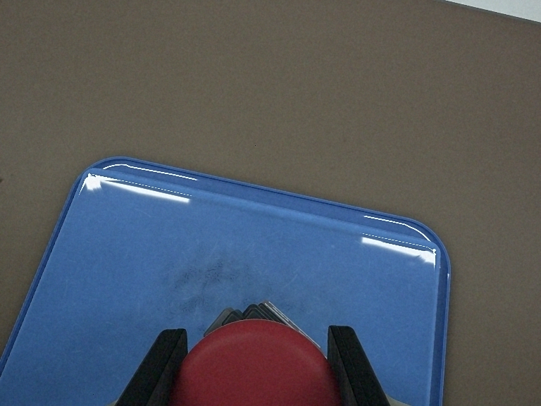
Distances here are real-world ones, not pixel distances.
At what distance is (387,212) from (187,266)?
178 millimetres

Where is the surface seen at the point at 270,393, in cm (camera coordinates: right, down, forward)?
(0.0, 4.1, 6.7)

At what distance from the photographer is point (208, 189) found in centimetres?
28.0

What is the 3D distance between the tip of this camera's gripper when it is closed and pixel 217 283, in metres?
0.15

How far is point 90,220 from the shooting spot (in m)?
0.24

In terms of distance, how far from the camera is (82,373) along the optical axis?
0.21 m

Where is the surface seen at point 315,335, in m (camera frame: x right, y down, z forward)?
(0.032, 0.093, 0.221)

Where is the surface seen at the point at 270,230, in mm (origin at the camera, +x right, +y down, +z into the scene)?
(0, 21, 240)

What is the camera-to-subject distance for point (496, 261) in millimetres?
271

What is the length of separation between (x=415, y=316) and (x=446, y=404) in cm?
8.2

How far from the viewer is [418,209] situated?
11.12 inches

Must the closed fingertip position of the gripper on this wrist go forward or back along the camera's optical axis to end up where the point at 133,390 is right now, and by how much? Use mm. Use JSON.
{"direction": "back", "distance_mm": 27}

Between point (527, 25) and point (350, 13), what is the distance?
0.19m

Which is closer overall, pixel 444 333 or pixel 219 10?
pixel 444 333

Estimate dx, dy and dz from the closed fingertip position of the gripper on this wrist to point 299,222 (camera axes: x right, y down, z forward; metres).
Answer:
(0.025, -0.028, 0.155)

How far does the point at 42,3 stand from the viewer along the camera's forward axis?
33.7 centimetres

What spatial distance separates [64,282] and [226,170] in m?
0.15

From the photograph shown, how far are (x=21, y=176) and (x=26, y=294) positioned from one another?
0.11m

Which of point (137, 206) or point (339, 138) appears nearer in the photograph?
point (137, 206)

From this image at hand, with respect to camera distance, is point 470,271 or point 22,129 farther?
point 22,129

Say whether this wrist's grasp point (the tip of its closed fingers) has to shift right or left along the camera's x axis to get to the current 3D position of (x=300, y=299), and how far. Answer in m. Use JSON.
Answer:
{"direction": "right", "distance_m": 0.025}

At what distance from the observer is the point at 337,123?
304 mm

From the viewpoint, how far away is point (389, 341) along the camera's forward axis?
220mm

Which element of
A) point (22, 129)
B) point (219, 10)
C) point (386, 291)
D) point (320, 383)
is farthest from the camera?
point (219, 10)

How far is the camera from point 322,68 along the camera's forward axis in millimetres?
320

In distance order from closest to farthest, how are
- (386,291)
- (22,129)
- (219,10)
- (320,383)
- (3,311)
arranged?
(320,383)
(386,291)
(3,311)
(22,129)
(219,10)

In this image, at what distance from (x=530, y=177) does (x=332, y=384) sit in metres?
0.33
